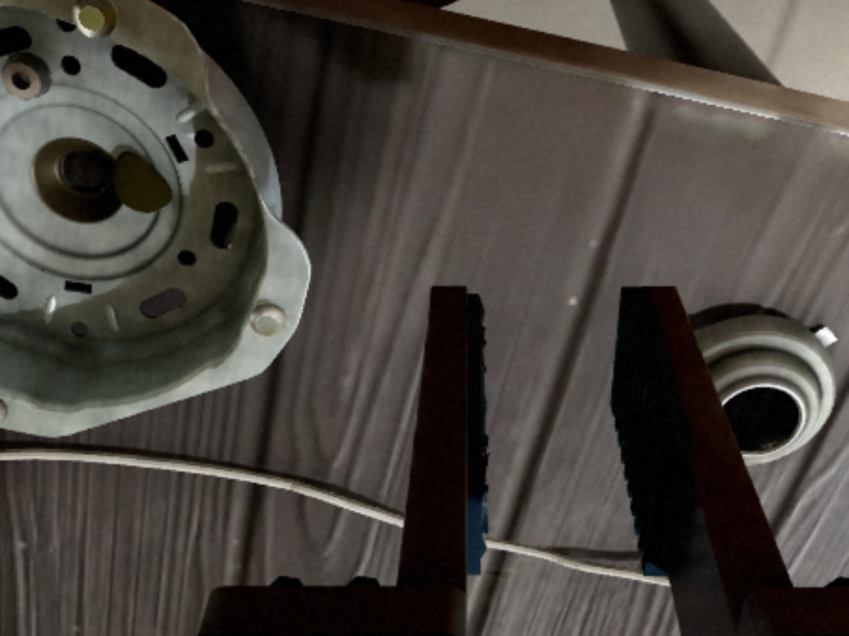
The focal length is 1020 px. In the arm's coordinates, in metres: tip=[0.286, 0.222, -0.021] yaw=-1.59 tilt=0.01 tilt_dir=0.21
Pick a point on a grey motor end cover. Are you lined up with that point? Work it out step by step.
Grey motor end cover: at (45, 380)
Going straight down, the gripper lands at: (533, 200)
Gap right in the image ≈ -0.106 m
Gap up in the image ≈ -0.034 m
Image right, in the arm's axes = (cos(yaw), sin(yaw)) = (cos(-1.59), sin(-1.59)) = (-0.019, -1.000)
Image up, in the arm's axes = (-sin(yaw), cos(yaw)) = (1.000, -0.019)
Move = gap right × image right + gap up × image up = -0.106 × (-0.019, -1.000) + (-0.034) × (1.000, -0.019) = (-0.032, 0.107) m
New position = tip + move = (0.286, 0.222) + (-0.032, 0.107) = (0.254, 0.329) m
Distance to move = √((-0.032)² + 0.107²) = 0.112 m
Lined up (within 0.02 m)? 0.112 ≥ 0.02, so no
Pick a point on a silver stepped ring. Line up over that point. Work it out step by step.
Silver stepped ring: at (743, 352)
Going straight down, the gripper lands at: (533, 200)
Gap right in the image ≈ 0.049 m
Gap up in the image ≈ -0.034 m
Image right, in the arm's axes = (cos(yaw), sin(yaw)) = (cos(-1.59), sin(-1.59)) = (-0.019, -1.000)
Image up, in the arm's axes = (-sin(yaw), cos(yaw)) = (1.000, -0.019)
Move = gap right × image right + gap up × image up = 0.049 × (-0.019, -1.000) + (-0.034) × (1.000, -0.019) = (-0.035, -0.048) m
New position = tip + move = (0.286, 0.222) + (-0.035, -0.048) = (0.251, 0.174) m
Distance to move = √((-0.035)² + (-0.048)²) = 0.059 m
Lined up before the move (within 0.02 m)? 0.059 ≥ 0.02, so no
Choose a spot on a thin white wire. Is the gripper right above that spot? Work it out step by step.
Thin white wire: at (150, 462)
Going straight down, the gripper lands at: (533, 200)
Gap right in the image ≈ -0.094 m
Gap up in the image ≈ -0.072 m
Image right, in the arm's axes = (cos(yaw), sin(yaw)) = (cos(-1.59), sin(-1.59)) = (-0.019, -1.000)
Image up, in the arm's axes = (-sin(yaw), cos(yaw)) = (1.000, -0.019)
Move = gap right × image right + gap up × image up = -0.094 × (-0.019, -1.000) + (-0.072) × (1.000, -0.019) = (-0.070, 0.095) m
New position = tip + move = (0.286, 0.222) + (-0.070, 0.095) = (0.216, 0.317) m
Distance to move = √((-0.070)² + 0.095²) = 0.118 m
Lined up (within 0.02 m)? 0.118 ≥ 0.02, so no
